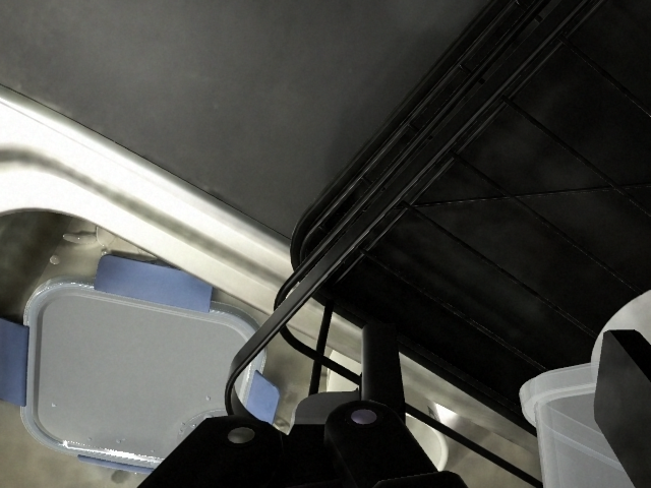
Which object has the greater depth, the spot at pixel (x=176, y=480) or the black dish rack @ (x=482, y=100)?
black dish rack @ (x=482, y=100)
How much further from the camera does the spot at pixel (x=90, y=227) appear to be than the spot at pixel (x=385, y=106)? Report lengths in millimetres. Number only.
185
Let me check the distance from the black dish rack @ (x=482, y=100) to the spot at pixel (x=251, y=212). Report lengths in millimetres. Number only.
180
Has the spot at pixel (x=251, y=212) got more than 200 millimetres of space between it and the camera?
Yes
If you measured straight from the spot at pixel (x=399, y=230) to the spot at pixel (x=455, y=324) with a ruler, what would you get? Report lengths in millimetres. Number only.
56
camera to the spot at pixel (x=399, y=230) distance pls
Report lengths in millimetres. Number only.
340
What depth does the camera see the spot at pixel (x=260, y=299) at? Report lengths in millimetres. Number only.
378
